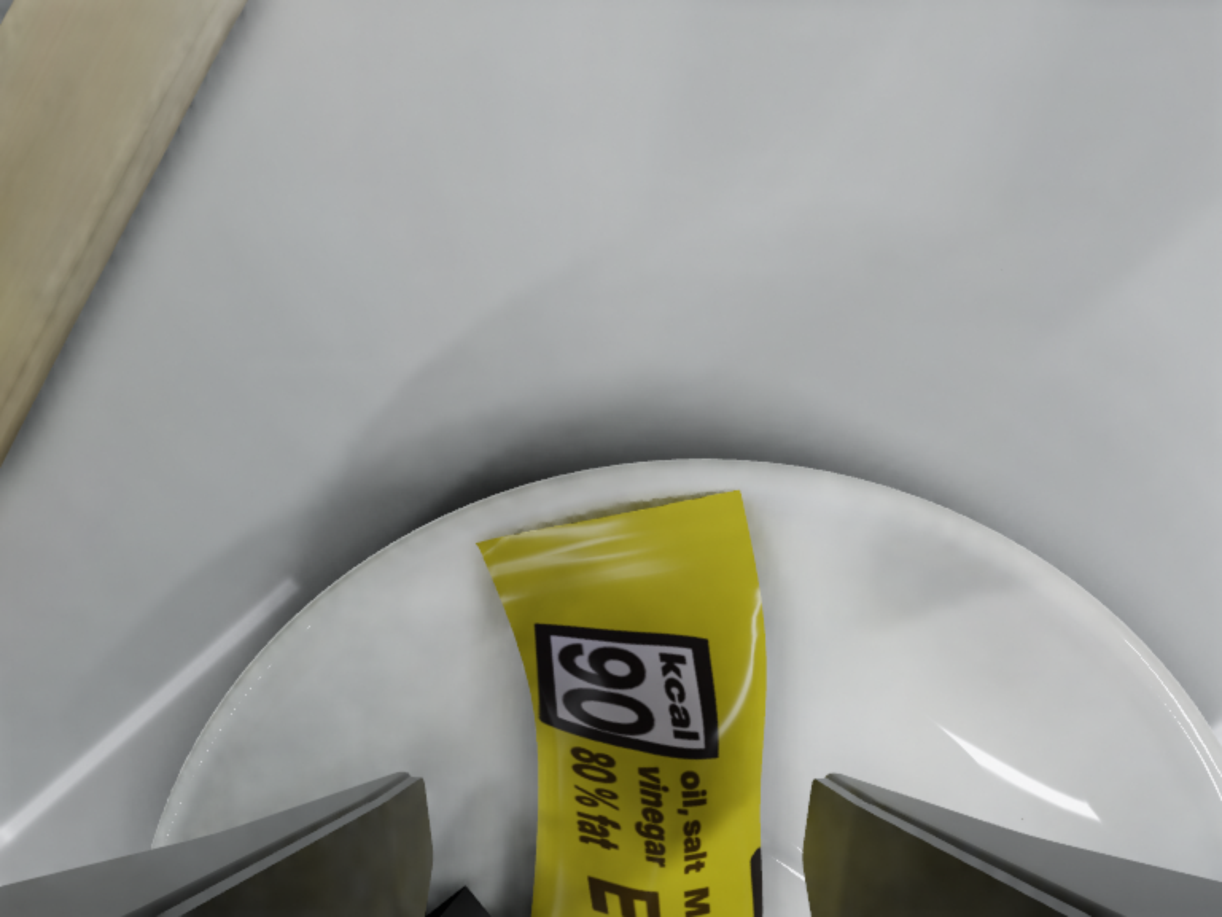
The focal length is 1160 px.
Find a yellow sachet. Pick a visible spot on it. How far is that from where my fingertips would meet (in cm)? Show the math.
Where the fingertips would meet: at (617, 813), depth ≈ 10.8 cm
Yellow sachet: at (586, 605), depth ≈ 11.7 cm
Ahead = object depth − fingertip depth = 11.7 − 10.8 = 0.9 cm
Right of the fingertips ≈ -0.3 cm
Down from the fingertips ≈ -1.8 cm
Straight-line distance = √(ahead² + right² + down²) = √(0.9² + (-0.3)² + (-1.8)²) = 2.0 cm
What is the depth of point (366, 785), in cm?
9.4
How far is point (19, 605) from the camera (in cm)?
13.8
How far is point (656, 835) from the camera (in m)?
0.119
